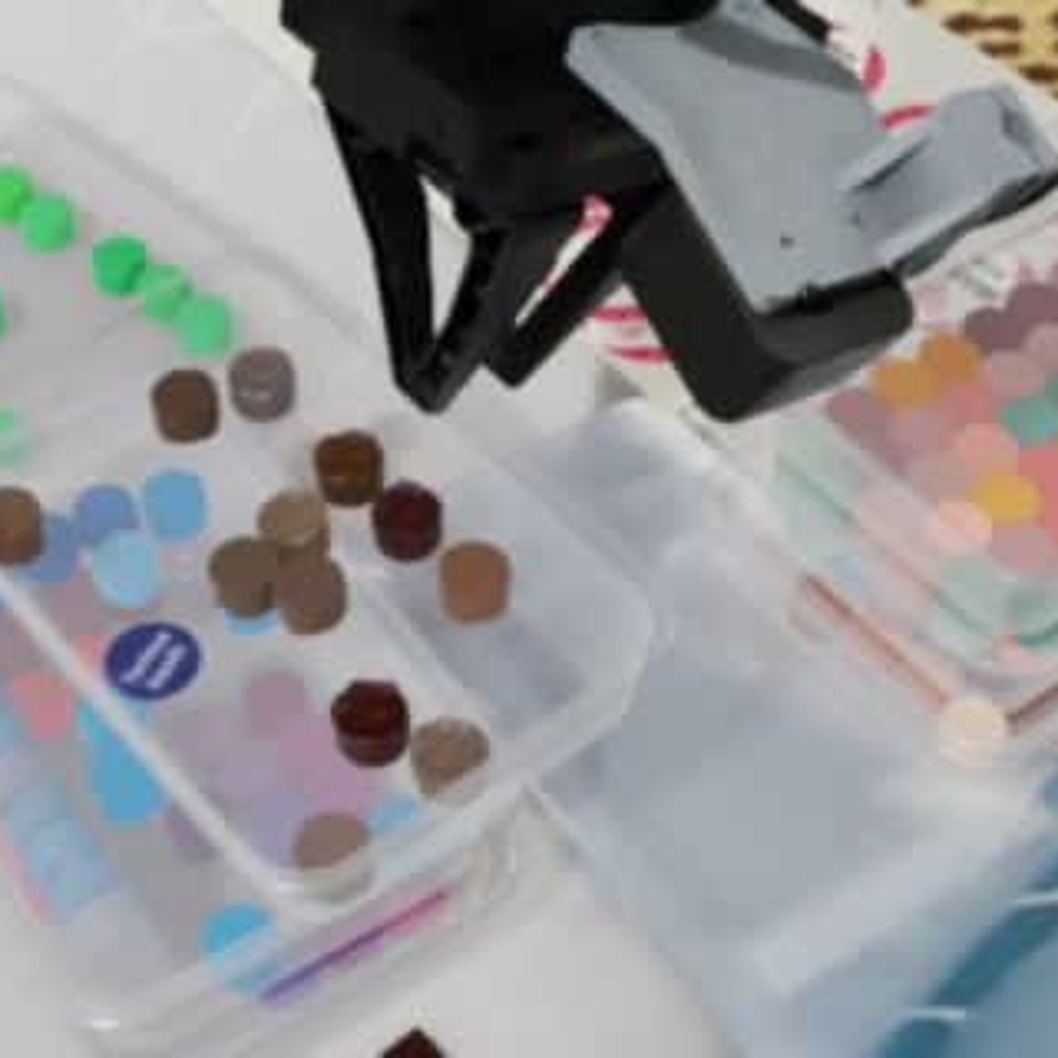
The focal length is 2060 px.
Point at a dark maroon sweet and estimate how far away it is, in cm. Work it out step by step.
Location: (368, 719)
Edge pixels: (370, 681), (370, 766)
Span in pixels = 766 - 681 = 85 px
True span ≈ 1.9 cm
Depth = focal length × true span / span in pixels = 2060 × 1.9 / 85 = 46.0 cm
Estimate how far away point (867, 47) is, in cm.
74.2
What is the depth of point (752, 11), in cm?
41.6
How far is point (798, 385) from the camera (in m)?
0.382
